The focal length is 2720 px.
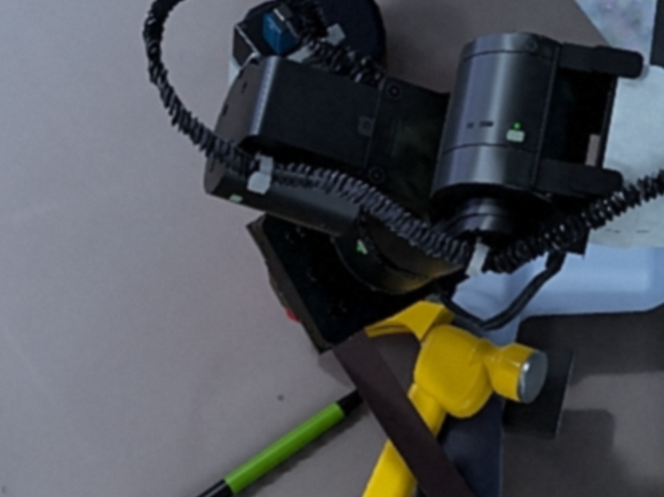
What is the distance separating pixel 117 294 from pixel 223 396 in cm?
8.2

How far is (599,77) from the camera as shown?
1057 mm

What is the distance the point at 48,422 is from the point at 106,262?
0.309 ft

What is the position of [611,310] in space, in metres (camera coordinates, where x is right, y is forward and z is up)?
(0.143, 1.386, -0.032)

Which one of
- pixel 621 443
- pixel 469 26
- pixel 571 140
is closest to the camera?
pixel 571 140

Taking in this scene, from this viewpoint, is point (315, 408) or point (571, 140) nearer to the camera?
point (571, 140)

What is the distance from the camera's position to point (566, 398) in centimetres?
140.5

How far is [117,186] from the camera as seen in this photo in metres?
1.47

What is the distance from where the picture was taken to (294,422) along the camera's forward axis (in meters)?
1.41

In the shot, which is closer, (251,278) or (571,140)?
(571,140)

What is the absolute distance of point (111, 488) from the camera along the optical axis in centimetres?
139.9

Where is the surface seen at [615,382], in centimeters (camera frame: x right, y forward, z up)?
(14.7, 140.8, -7.0)

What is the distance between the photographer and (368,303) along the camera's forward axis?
1208 millimetres

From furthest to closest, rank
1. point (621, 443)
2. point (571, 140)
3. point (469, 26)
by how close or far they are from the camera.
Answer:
point (469, 26) → point (621, 443) → point (571, 140)

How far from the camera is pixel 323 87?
108.8cm

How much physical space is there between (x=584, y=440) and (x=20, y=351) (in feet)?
0.98

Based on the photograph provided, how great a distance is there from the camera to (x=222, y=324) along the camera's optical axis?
1432 millimetres

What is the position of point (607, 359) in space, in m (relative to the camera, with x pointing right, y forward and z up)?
(0.143, 1.413, -0.058)

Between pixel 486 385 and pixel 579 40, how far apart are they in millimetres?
249

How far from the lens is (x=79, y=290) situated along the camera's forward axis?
1.44 metres

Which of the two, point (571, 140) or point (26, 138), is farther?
point (26, 138)

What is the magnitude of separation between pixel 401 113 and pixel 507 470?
346 millimetres

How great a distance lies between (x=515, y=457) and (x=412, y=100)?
0.34 m
